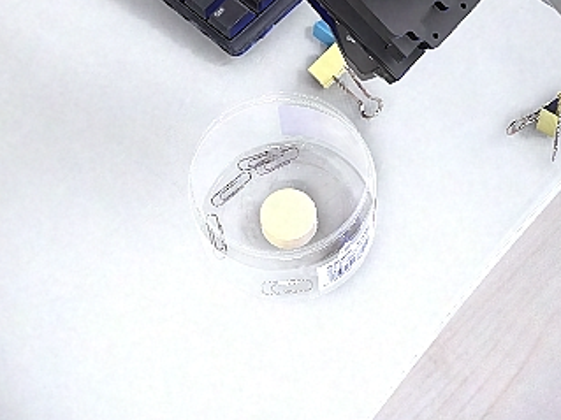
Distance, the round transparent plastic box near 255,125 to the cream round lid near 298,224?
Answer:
around 6.2 cm
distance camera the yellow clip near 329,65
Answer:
around 76.2 cm
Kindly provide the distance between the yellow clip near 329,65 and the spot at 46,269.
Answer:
around 20.4 cm
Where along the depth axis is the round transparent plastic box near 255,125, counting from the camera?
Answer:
around 72.8 cm
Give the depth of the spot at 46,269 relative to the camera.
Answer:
around 73.4 cm
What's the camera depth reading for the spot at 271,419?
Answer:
around 68.9 cm
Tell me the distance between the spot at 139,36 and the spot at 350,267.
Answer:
around 20.9 cm
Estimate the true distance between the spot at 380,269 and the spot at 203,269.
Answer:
around 10.0 cm
